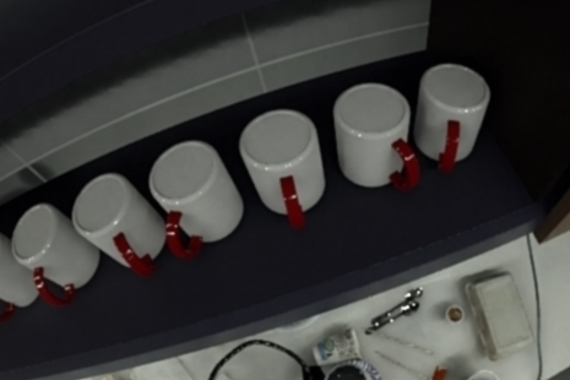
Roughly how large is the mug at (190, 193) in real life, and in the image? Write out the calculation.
Physical span ≈ 11.9 cm
Edges: (168, 149), (214, 240)
Apparent span = √((214 − 168)² + (240 − 149)²) = 102 px
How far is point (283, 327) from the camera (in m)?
0.933
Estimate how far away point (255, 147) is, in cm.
38.8
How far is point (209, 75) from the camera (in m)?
0.495
